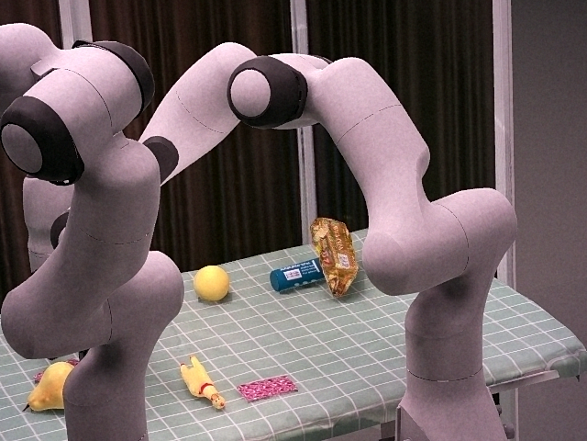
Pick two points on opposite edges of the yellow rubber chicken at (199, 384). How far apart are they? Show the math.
True size ~ 3.6 cm
Edge pixels: (190, 391), (209, 379)
Apparent size = sqrt((209 - 190)**2 + (391 - 379)**2) = 22 px
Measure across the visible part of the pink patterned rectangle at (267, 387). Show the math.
True size ~ 8.6 cm
Edge pixels: (241, 393), (292, 382)
Apparent size = sqrt((292 - 241)**2 + (393 - 382)**2) = 52 px
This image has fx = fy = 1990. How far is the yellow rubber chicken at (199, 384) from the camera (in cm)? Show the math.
Distance from the camera = focal length * true size / apparent size = 1990 * 3.6 / 22 = 325.6 cm
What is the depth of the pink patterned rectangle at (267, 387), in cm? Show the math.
Distance from the camera = focal length * true size / apparent size = 1990 * 8.6 / 52 = 329.1 cm
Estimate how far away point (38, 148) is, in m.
2.37
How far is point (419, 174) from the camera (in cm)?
277.4
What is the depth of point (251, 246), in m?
3.87
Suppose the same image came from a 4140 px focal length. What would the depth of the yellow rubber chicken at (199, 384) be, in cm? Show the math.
Distance from the camera = focal length * true size / apparent size = 4140 * 3.6 / 22 = 677.5 cm
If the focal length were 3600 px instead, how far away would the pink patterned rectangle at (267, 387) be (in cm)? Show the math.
Distance from the camera = focal length * true size / apparent size = 3600 * 8.6 / 52 = 595.4 cm
